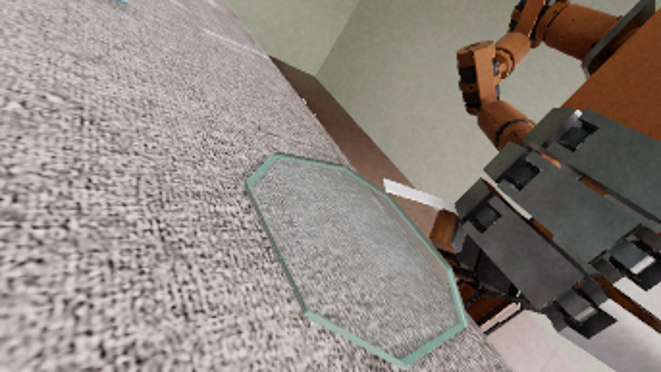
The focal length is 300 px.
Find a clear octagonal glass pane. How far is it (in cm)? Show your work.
Pixel: (396, 272)
Opposite edges: (267, 160), (429, 352)
Size in the image = sqrt((429 - 267)**2 + (352 - 160)**2) = 251 px
Actual size ~ 13.6 cm
Distance = focal length * actual size / size in the image = 300 * 13.6 / 251 = 16.3 cm
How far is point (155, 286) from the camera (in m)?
0.098
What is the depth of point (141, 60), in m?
0.210
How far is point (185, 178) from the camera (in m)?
0.145
